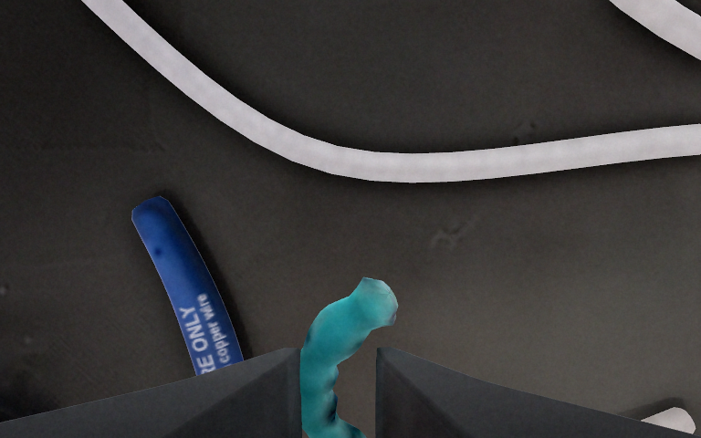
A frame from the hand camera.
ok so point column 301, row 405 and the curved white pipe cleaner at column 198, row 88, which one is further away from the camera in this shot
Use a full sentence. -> Of point column 301, row 405 and the curved white pipe cleaner at column 198, row 88, the more remote from the camera is the curved white pipe cleaner at column 198, row 88.
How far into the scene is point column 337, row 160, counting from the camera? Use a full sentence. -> The image puts point column 337, row 160 at a depth of 12.4 centimetres.
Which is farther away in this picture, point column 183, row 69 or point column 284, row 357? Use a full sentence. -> In terms of distance to the camera, between point column 183, row 69 and point column 284, row 357 the larger belongs to point column 183, row 69.
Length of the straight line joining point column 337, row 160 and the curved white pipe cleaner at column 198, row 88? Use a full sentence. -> distance from point column 337, row 160 to the curved white pipe cleaner at column 198, row 88 is roughly 3.7 centimetres
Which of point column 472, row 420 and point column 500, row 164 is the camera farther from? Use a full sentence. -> As for point column 472, row 420 and point column 500, row 164, the farther away is point column 500, row 164.
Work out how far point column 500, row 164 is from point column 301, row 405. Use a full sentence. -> A string stretched from point column 500, row 164 to point column 301, row 405 would measure 7.4 centimetres.
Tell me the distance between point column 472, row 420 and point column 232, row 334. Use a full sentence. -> The 3D distance between point column 472, row 420 and point column 232, row 334 comes to 11.2 centimetres.
